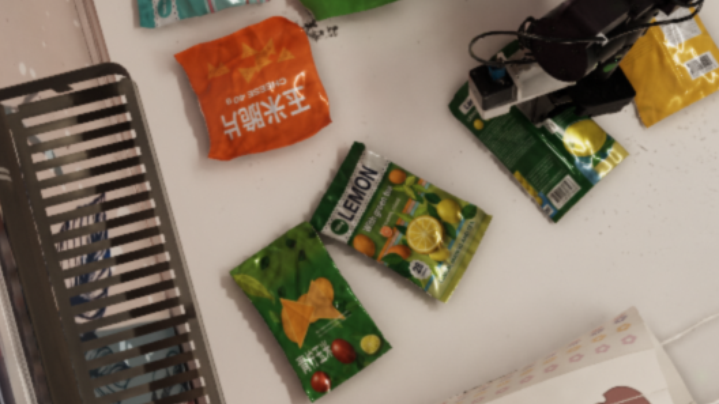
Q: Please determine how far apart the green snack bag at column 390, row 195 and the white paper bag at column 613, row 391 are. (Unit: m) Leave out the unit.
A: 0.32
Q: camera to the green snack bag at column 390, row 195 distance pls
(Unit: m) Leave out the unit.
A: 1.42
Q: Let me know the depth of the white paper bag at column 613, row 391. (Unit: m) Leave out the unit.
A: 1.21
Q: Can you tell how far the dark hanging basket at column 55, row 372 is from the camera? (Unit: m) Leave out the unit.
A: 1.08
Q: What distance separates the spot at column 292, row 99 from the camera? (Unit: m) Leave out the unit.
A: 1.44
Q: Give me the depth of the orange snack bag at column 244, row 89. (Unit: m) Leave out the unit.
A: 1.44
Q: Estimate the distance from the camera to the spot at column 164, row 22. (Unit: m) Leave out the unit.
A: 1.49
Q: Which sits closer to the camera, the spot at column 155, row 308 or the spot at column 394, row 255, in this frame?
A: spot at column 155, row 308
